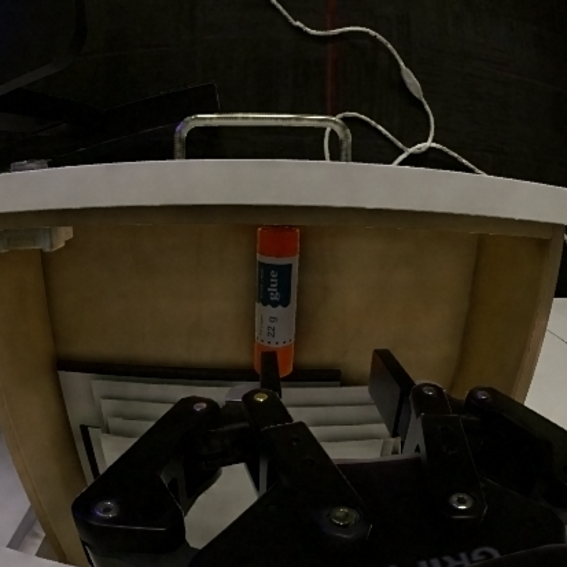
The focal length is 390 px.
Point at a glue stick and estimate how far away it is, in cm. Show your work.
Pixel: (278, 240)
Endpoints: (275, 347), (278, 226)
Size in the image = √((278 − 275)² + (347 − 226)²) = 121 px
True size ≈ 8.2 cm
Distance = focal length × true size / size in the image = 390 × 8.2 / 121 = 26.4 cm
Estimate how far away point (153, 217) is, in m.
0.185
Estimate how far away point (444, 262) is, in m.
0.273
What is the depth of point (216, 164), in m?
0.156
